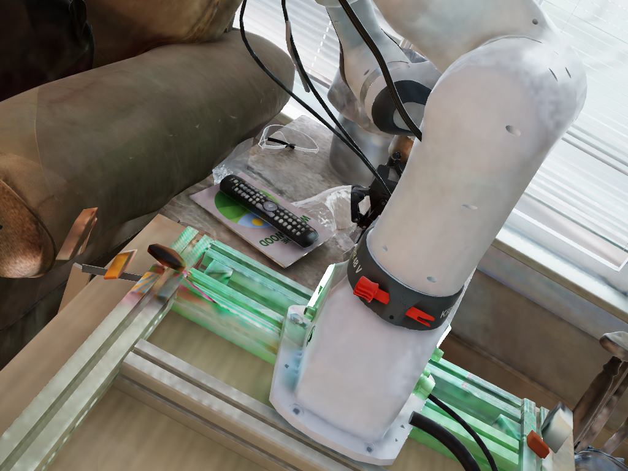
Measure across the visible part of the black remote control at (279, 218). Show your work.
True size ≈ 21.1 cm
Edges: (222, 178), (314, 242)
Size in pixels = √((314 − 222)² + (242 − 178)²) = 112 px
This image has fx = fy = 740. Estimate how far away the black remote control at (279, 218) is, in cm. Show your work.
Distance = focal length × true size ÷ size in pixels = 740 × 21.1 ÷ 112 = 139.4 cm
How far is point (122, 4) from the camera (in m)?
1.486
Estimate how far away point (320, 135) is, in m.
1.746
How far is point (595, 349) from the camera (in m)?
1.881
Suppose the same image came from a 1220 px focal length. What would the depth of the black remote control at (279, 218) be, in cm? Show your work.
Distance = focal length × true size ÷ size in pixels = 1220 × 21.1 ÷ 112 = 229.8 cm
